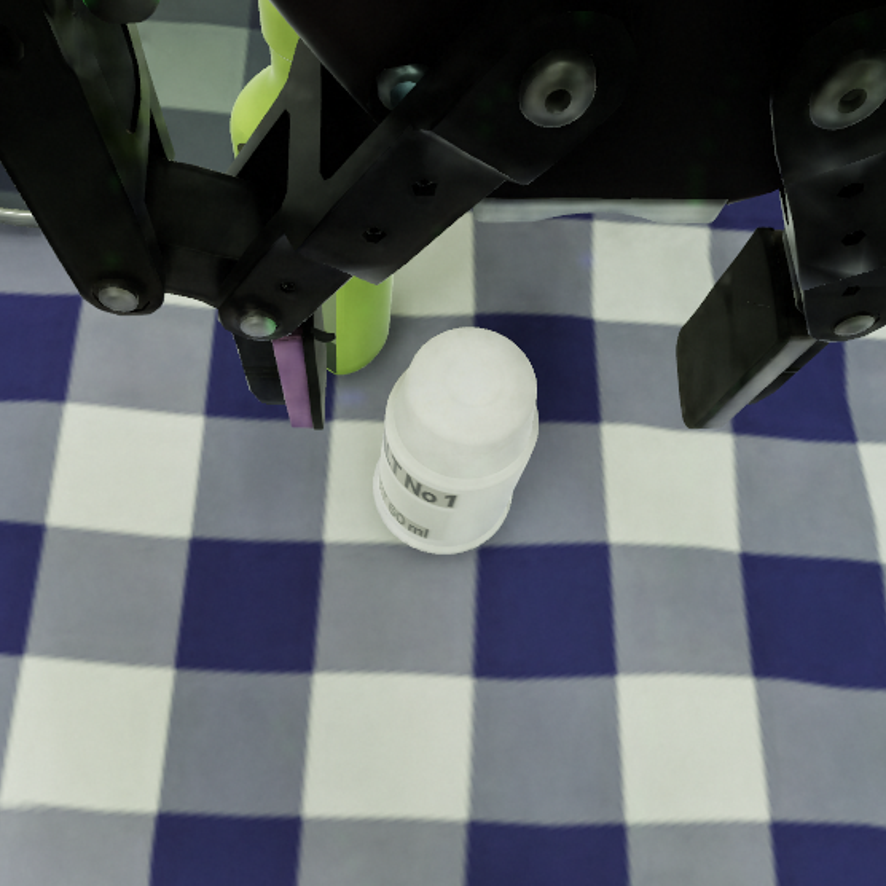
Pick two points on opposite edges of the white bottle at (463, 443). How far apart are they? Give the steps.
Actual size ≈ 3.8 cm
Opposite edges: (385, 412), (523, 467)
Size in the image = √((523 - 385)² + (467 - 412)²) = 149 px
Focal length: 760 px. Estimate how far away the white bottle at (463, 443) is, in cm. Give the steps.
Distance = focal length × actual size / size in the image = 760 × 3.8 / 149 = 19.4 cm
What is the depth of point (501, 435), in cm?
17.4
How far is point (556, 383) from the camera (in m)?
0.256
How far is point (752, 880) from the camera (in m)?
0.214
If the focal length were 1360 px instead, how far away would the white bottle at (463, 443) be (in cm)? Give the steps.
Distance = focal length × actual size / size in the image = 1360 × 3.8 / 149 = 34.7 cm
